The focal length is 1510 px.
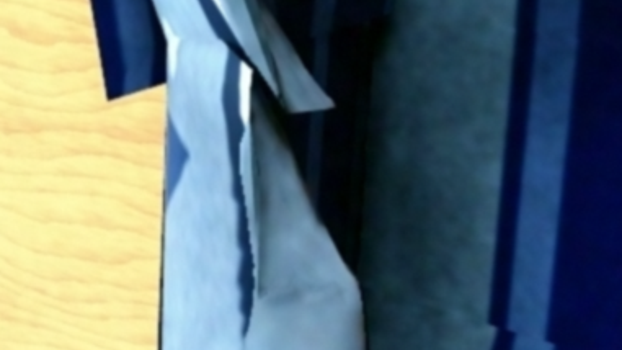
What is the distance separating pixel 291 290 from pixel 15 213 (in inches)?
8.50

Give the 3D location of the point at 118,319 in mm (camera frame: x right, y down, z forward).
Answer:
(-43, 32, 336)

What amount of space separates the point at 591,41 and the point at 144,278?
4.75 inches

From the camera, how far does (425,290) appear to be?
282mm

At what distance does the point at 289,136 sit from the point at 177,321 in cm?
6.0

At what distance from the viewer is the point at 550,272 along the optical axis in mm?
269

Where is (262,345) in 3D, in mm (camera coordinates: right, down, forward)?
(-4, 15, 130)

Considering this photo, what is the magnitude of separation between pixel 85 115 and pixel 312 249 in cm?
19.2

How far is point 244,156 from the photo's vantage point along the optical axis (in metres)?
0.139

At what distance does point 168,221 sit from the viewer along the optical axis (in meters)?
0.198

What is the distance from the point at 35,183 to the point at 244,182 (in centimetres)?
20.6

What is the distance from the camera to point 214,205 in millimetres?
171

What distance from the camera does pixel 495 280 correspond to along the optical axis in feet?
0.901

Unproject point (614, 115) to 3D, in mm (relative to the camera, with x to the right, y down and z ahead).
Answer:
(51, -10, 256)

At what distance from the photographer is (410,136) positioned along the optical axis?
0.905 feet

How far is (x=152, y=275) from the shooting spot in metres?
0.328

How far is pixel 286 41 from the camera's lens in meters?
0.150
